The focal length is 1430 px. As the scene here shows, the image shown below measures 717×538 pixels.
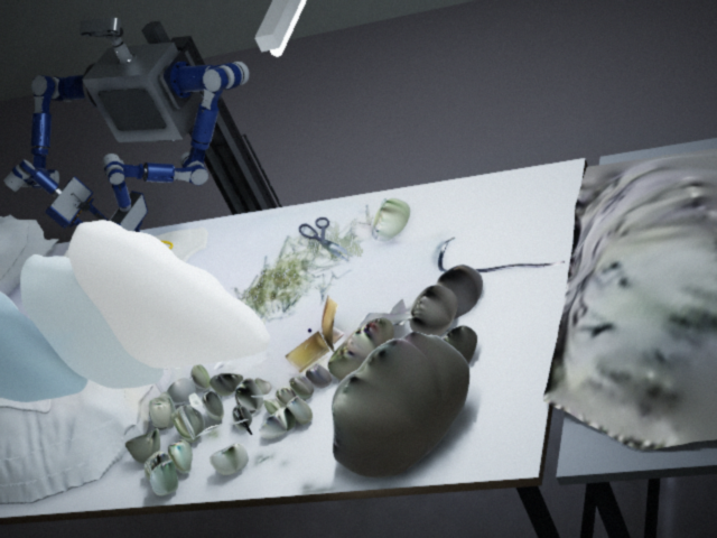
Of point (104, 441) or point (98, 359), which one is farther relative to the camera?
point (104, 441)

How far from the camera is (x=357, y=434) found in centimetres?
356.2

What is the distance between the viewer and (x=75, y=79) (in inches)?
190.71

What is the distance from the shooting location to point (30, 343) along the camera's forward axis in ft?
11.789

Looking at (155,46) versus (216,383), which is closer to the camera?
(216,383)

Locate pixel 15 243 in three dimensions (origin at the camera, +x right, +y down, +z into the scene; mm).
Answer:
(-1225, -90, 5092)

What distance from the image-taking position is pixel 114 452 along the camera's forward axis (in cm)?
409.5

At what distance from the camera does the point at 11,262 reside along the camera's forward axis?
16.533ft

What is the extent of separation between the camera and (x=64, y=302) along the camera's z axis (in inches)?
135.22

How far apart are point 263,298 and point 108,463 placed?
72.0cm

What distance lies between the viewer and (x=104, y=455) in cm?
408.4

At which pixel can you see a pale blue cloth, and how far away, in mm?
(44, 296), 3438 mm

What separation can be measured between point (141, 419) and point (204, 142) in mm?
955

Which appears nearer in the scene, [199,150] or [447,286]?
[447,286]

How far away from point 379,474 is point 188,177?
136.8 cm

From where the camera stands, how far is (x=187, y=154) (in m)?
4.649

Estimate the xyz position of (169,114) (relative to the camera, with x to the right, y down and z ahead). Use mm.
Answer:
(-616, -503, 4659)

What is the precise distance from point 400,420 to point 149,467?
2.683ft
